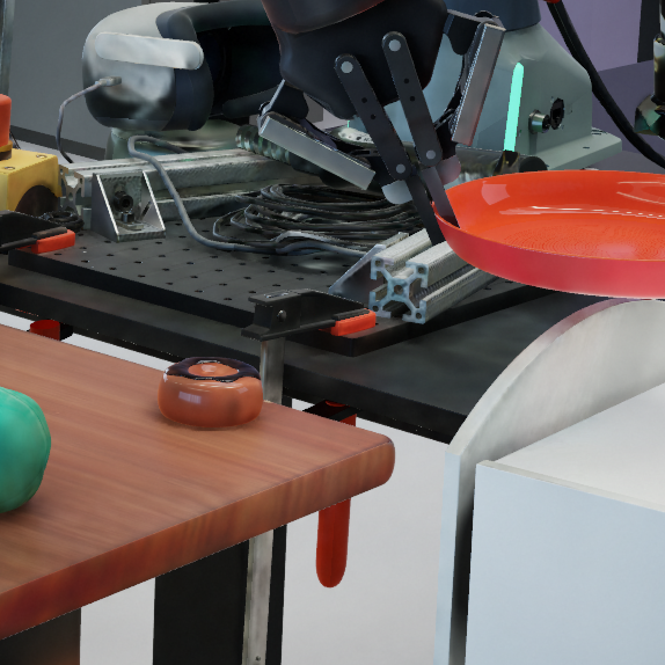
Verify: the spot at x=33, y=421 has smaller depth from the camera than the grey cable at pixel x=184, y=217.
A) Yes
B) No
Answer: A
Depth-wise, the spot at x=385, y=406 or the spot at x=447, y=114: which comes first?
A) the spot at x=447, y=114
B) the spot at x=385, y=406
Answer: A
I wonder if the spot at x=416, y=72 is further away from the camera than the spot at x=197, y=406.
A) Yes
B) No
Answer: B
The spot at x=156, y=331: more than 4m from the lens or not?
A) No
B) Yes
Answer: A
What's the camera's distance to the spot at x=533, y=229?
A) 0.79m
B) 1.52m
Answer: B
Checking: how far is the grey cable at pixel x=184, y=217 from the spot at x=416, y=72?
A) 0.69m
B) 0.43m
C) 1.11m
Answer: A
